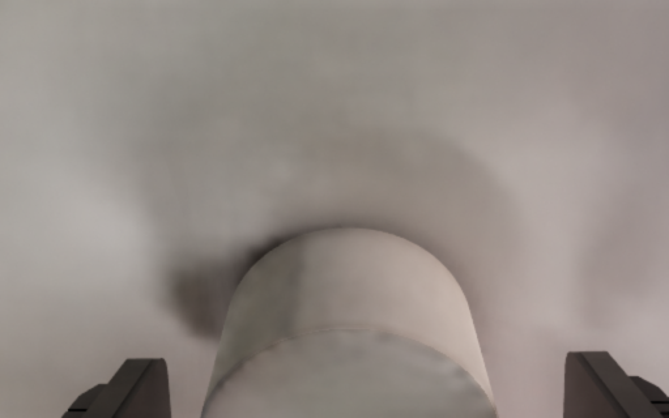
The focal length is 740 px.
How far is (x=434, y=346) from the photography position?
121mm

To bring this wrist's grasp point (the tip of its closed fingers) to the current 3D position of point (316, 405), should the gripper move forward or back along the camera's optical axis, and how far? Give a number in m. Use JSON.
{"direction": "back", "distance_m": 0.025}

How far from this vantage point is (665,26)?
0.135m

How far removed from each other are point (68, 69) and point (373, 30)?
58 mm

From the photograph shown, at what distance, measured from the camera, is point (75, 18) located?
0.136 meters

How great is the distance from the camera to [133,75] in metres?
0.140

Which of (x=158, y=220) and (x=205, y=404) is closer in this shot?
(x=205, y=404)

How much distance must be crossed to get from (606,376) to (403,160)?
0.055 metres

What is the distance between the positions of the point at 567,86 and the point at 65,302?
114 millimetres

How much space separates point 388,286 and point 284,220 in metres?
0.031

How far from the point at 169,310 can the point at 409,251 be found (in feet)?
0.180

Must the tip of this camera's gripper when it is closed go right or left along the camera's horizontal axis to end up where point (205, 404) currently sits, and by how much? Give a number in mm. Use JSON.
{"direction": "left", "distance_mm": 28}

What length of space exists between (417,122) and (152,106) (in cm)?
5.1

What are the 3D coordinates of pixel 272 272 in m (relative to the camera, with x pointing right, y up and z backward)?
(-0.012, -0.012, -0.144)

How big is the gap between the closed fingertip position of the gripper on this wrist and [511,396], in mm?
41

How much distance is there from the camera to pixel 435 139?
14.5cm

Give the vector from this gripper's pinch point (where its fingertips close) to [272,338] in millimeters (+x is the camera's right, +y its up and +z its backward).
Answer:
(-16, 16, 29)

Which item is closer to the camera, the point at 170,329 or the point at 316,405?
the point at 316,405

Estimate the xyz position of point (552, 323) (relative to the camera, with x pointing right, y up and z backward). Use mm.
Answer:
(48, -25, -163)

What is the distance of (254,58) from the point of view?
0.139 metres

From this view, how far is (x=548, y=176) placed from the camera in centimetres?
14.8

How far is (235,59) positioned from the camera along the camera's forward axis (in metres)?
0.139

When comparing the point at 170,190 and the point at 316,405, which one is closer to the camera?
the point at 316,405

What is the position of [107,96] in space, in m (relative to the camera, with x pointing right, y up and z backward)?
(-0.043, 0.022, -0.142)

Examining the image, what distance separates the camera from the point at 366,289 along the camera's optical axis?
130 mm
